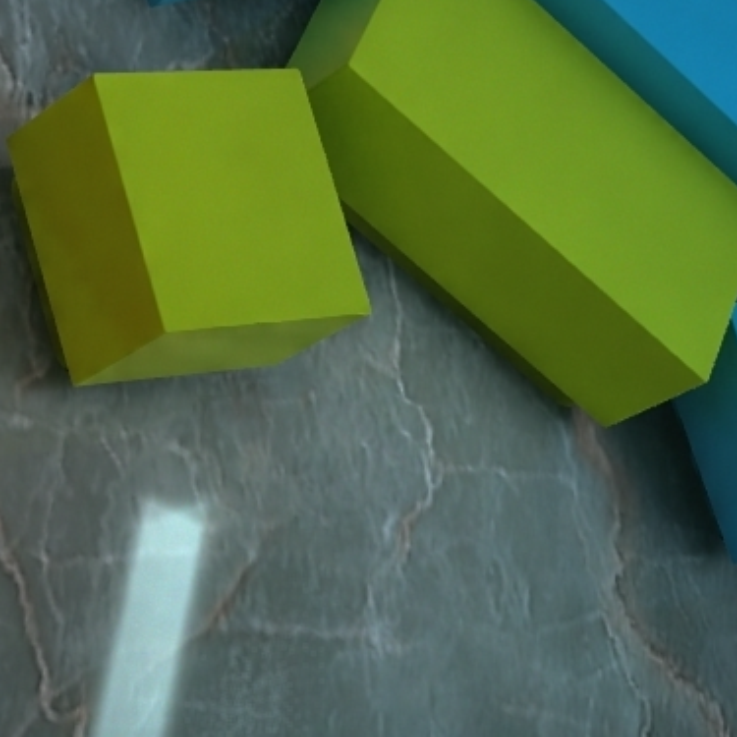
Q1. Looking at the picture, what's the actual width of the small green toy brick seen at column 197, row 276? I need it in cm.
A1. ~3.7 cm

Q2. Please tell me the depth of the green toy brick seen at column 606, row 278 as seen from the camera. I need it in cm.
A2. ~36.4 cm

